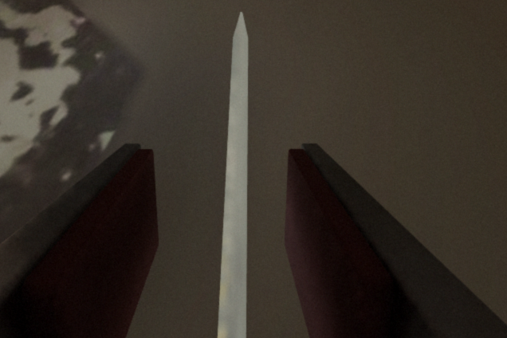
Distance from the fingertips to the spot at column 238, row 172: 0.019 m.
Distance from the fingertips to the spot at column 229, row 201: 0.014 m.
